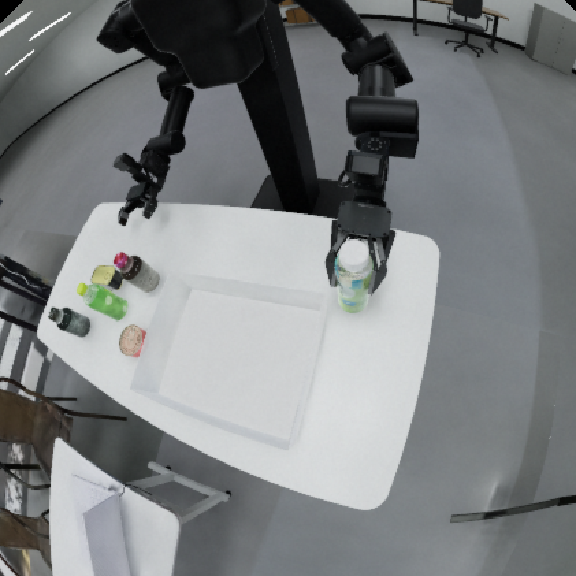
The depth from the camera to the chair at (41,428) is 99.5 cm.
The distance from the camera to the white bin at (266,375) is 51.5 cm.
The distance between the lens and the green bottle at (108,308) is 59.6 cm.
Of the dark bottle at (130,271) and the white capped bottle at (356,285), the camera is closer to the white capped bottle.
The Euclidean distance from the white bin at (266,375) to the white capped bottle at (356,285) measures 25.2 cm.
